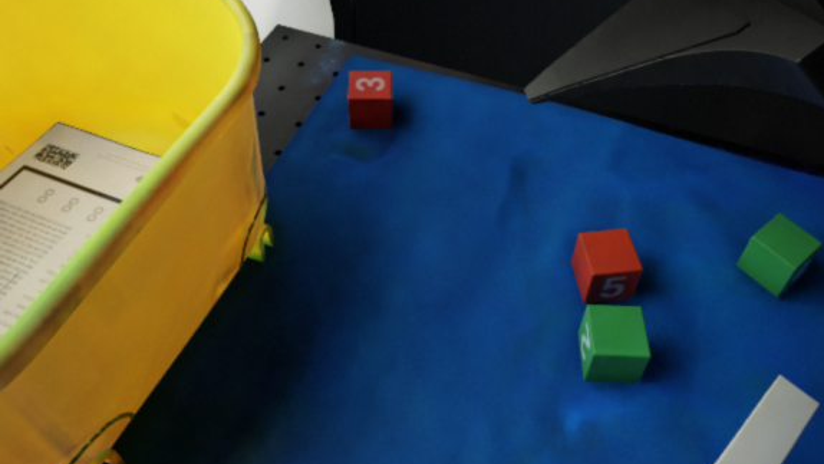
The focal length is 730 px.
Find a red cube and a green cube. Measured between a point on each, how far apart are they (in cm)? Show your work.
Red cube: pixel (607, 275), depth ≈ 40.5 cm
Green cube: pixel (618, 338), depth ≈ 37.6 cm
Offset across the image ≈ 2.7 cm
Depth offset = 40.5 - 37.6 = 2.9 cm
Straight-line distance = sqrt(offset across the image^2 + depth offset^2) = sqrt(2.7^2 + 2.9^2) = 4.0 cm
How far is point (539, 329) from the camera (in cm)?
41.2
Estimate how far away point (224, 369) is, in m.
0.387
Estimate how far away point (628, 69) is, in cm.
24.1
